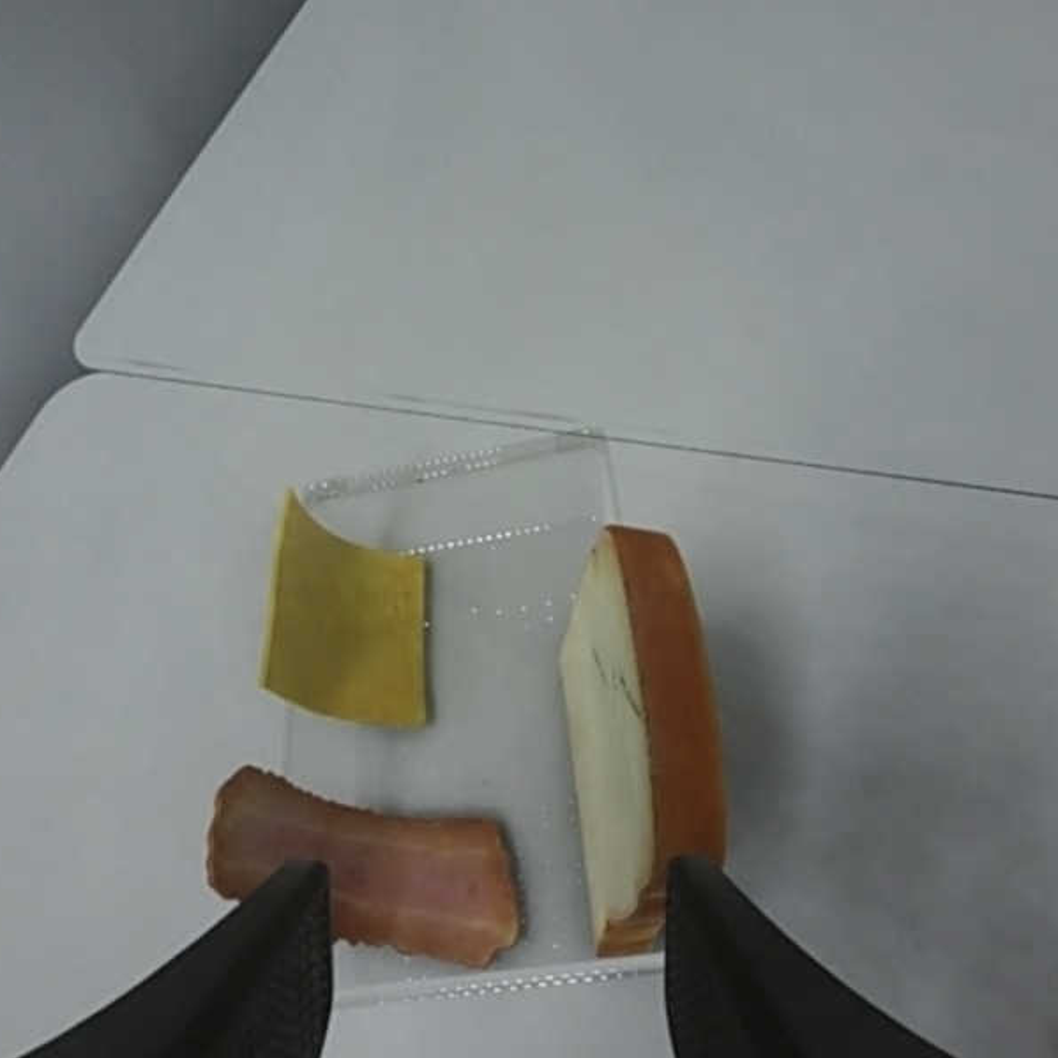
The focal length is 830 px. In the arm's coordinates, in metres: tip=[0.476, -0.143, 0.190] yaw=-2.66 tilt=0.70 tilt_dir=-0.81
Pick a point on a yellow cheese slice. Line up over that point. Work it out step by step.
Yellow cheese slice: pixel (354, 624)
Where the gripper would land: (629, 963)
Gap right in the image ≈ -0.111 m
Gap up in the image ≈ 0.127 m
Image right, in the arm's axes = (cos(yaw), sin(yaw)) = (cos(-2.66), sin(-2.66)) = (-0.886, -0.463)
Image up, in the arm's axes = (-sin(yaw), cos(yaw)) = (0.463, -0.886)
Move = gap right * image right + gap up * image up = -0.111 * (-0.886, -0.463) + 0.127 * (0.463, -0.886) = (0.157, -0.061) m
Target = tip + move = (0.476, -0.143) + (0.157, -0.061) = (0.633, -0.204) m
Distance to move = sqrt(0.157^2 + (-0.061)^2) = 0.168 m
Lined up before moving (within 0.02 m)? 0.168 >= 0.02, so no
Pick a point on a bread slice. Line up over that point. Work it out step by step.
Bread slice: pixel (613, 636)
Where the gripper would land: (629, 963)
Gap right in the image ≈ 0.009 m
Gap up in the image ≈ 0.077 m
Image right, in the arm's axes = (cos(yaw), sin(yaw)) = (cos(-2.66), sin(-2.66)) = (-0.886, -0.463)
Image up, in the arm's axes = (-sin(yaw), cos(yaw)) = (0.463, -0.886)
Move = gap right * image right + gap up * image up = 0.009 * (-0.886, -0.463) + 0.077 * (0.463, -0.886) = (0.028, -0.072) m
Target = tip + move = (0.476, -0.143) + (0.028, -0.072) = (0.504, -0.215) m
Distance to move = sqrt(0.028^2 + (-0.072)^2) = 0.077 m
Lined up before moving (within 0.02 m)? 0.077 >= 0.02, so no
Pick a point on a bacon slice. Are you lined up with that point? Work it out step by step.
Bacon slice: pixel (396, 875)
Where the gripper would land: (629, 963)
Gap right in the image ≈ -0.090 m
Gap up in the image ≈ 0.031 m
Image right, in the arm's axes = (cos(yaw), sin(yaw)) = (cos(-2.66), sin(-2.66)) = (-0.886, -0.463)
Image up, in the arm's axes = (-sin(yaw), cos(yaw)) = (0.463, -0.886)
Move = gap right * image right + gap up * image up = -0.090 * (-0.886, -0.463) + 0.031 * (0.463, -0.886) = (0.094, 0.014) m
Target = tip + move = (0.476, -0.143) + (0.094, 0.014) = (0.570, -0.129) m
Distance to move = sqrt(0.094^2 + 0.014^2) = 0.095 m
Lined up (within 0.02 m)? 0.095 >= 0.02, so no
